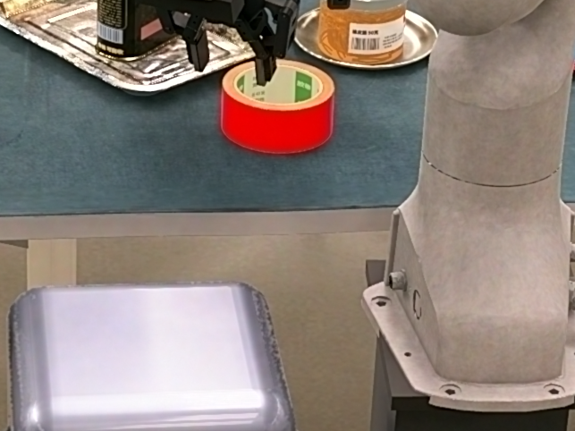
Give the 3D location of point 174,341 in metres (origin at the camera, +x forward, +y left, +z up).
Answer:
(1.907, 0.086, -0.096)

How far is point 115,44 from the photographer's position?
7.787 feet

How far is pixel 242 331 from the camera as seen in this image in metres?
1.924

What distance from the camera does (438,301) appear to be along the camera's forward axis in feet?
6.231

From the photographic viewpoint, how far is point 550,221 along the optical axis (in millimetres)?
1931

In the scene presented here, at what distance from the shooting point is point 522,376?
6.235ft

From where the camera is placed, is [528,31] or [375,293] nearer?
[528,31]

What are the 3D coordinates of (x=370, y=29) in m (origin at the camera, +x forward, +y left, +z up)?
(2.377, -0.079, 0.177)

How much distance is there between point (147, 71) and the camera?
236.8 centimetres

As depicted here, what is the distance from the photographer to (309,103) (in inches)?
87.94

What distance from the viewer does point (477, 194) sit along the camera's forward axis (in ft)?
6.264

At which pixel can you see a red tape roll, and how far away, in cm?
[270,128], 222.9 cm

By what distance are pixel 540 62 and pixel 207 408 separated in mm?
361

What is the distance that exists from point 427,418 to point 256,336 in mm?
167

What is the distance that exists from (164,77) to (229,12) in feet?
0.889

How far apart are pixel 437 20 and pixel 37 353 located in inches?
15.64
